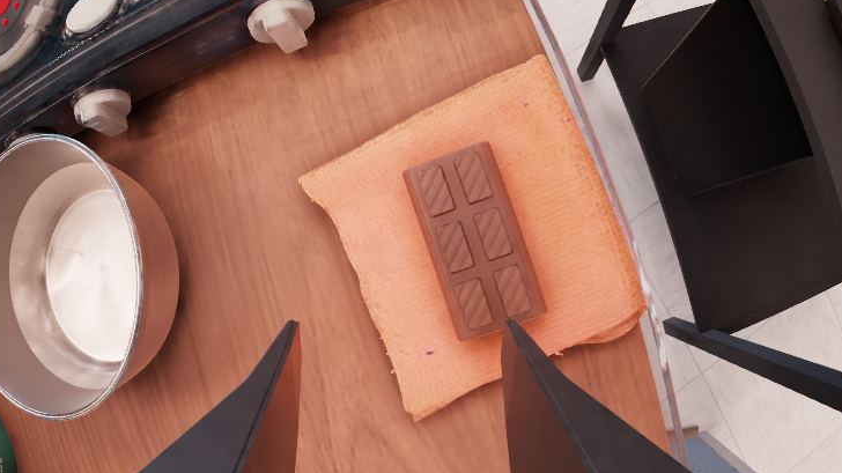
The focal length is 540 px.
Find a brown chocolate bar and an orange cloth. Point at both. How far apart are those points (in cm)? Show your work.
Brown chocolate bar: pixel (447, 214), depth ≈ 18.5 cm
Orange cloth: pixel (404, 307), depth ≈ 19.8 cm
Offset in the image plane ≈ 3.7 cm
Depth offset = 19.8 - 18.5 = 1.3 cm
Straight-line distance = √(offset in the image plane² + depth offset²) = √(3.7² + 1.3²) = 3.9 cm
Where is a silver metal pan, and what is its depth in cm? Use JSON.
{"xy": [67, 341], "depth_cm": 23.8}
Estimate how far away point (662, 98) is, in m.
0.63
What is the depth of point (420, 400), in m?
0.20
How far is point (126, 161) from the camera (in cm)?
23.7
